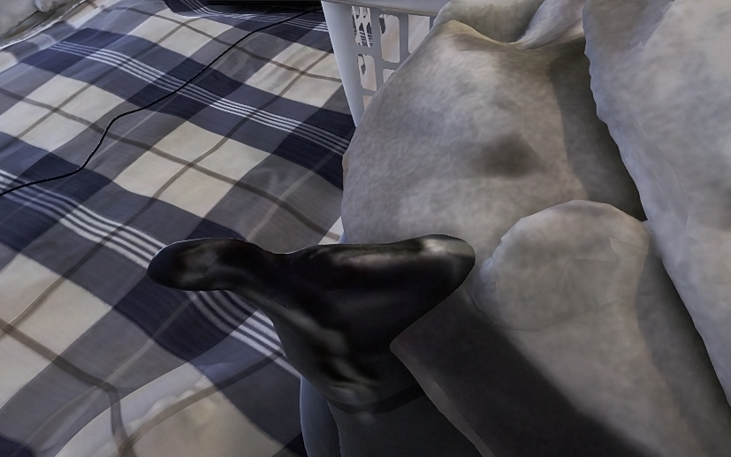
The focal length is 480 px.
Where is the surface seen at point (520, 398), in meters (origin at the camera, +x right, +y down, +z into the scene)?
(0.046, 0.051, 0.150)

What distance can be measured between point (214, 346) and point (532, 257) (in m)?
0.436

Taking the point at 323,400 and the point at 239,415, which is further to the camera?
the point at 239,415

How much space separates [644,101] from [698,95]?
12mm

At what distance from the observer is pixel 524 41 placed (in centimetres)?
23.2

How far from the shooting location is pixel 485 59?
0.194m

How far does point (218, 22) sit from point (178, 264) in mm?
980

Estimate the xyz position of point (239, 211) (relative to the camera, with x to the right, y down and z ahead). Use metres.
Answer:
(-0.173, -0.023, 0.635)

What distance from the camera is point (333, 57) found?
917 millimetres

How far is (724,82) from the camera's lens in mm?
137

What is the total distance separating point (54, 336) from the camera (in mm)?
496

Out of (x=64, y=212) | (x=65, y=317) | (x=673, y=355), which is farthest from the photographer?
(x=64, y=212)

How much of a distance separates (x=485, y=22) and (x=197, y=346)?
1.387 feet

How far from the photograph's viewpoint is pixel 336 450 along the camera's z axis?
0.780 feet

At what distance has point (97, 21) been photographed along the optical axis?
0.976 m

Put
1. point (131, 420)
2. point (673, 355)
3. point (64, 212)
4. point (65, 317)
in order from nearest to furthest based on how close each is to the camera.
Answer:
1. point (673, 355)
2. point (131, 420)
3. point (65, 317)
4. point (64, 212)

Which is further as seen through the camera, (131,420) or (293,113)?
(293,113)

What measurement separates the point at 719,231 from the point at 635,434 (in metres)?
0.058

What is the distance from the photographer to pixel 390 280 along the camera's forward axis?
0.158 m

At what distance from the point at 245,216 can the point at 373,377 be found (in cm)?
48.6

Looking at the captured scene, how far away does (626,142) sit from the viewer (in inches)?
5.83

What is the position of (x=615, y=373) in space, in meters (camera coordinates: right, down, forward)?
(0.070, 0.041, 0.144)

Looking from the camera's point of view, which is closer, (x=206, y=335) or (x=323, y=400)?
(x=323, y=400)
